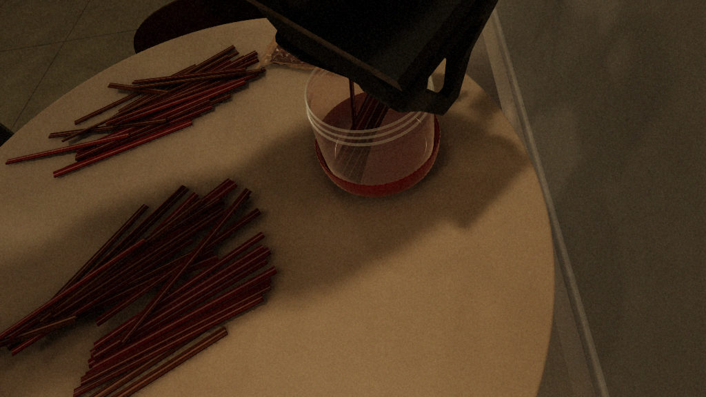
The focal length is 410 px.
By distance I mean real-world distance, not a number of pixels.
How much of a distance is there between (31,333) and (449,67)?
304mm

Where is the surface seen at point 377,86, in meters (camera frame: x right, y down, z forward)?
(0.009, -0.039, 0.143)

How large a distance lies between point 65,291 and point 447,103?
27.5cm

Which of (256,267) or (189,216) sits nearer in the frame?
(256,267)

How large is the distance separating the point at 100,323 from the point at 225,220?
0.10 metres

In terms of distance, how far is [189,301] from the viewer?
0.27 meters

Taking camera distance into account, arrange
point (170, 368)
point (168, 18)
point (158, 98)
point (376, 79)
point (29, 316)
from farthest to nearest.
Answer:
point (168, 18) → point (158, 98) → point (29, 316) → point (170, 368) → point (376, 79)

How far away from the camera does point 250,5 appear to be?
2.148ft

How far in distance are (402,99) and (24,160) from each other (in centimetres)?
39.3

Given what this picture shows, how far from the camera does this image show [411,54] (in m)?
0.12

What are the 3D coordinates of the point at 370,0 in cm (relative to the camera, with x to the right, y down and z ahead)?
(0.5, -6.2, 12.7)

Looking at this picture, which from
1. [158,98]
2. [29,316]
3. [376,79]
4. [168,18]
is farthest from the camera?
[168,18]

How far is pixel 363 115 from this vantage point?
274mm

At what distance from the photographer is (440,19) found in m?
0.12

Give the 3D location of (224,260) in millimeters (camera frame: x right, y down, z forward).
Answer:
(-88, 43, 280)

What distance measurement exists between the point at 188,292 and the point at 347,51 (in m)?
0.21

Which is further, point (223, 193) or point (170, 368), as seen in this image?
point (223, 193)

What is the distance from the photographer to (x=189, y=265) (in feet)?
0.91

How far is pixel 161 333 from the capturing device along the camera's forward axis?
25.8 cm

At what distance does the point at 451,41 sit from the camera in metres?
0.14

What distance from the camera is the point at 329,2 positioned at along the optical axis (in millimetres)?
127

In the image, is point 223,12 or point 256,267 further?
point 223,12
